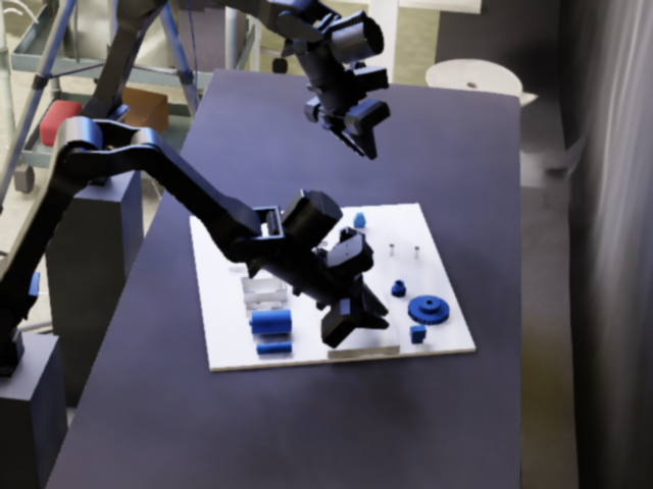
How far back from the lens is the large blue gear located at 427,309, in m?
About 1.93 meters.
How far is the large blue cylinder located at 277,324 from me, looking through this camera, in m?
About 1.88 meters.
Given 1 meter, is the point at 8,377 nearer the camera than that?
No.
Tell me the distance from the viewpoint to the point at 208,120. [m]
About 2.41 meters.
